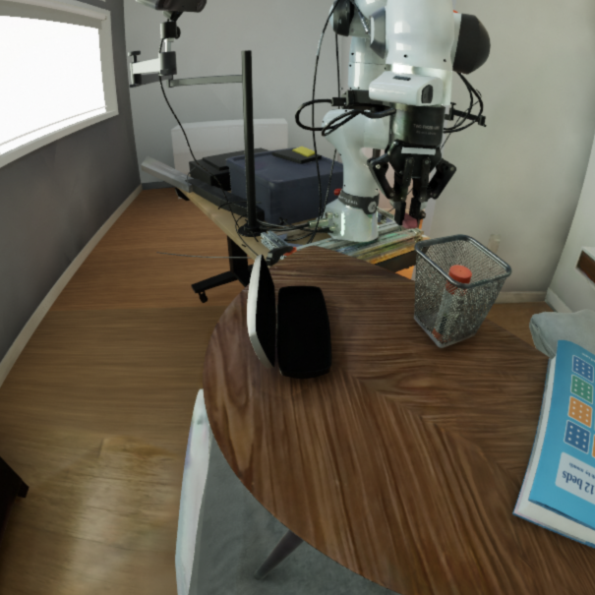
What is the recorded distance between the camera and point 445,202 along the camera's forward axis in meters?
1.822

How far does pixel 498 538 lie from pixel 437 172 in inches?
18.61

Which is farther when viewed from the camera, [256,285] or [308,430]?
[256,285]

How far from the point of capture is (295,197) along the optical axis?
49.29 inches

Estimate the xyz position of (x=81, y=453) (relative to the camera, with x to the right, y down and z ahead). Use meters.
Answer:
(-0.907, 0.666, 1.260)

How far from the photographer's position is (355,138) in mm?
937

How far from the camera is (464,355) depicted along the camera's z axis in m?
0.428

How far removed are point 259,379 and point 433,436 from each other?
0.201 m

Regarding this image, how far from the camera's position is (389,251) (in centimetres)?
116.1

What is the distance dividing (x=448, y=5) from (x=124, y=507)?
160.5 centimetres

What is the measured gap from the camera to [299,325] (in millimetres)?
476

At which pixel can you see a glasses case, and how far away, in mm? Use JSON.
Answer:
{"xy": [297, 314], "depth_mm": 490}

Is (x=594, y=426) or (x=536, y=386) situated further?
(x=536, y=386)

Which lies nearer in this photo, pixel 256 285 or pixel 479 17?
pixel 256 285

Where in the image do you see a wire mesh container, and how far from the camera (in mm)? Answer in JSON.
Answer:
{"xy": [466, 330], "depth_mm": 432}

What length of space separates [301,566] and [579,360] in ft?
2.098

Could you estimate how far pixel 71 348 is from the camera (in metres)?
1.784

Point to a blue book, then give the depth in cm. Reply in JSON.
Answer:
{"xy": [590, 420], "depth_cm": 29.1}

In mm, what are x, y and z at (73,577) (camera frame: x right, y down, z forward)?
(-755, 972, 825)

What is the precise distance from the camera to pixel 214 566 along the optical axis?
639mm
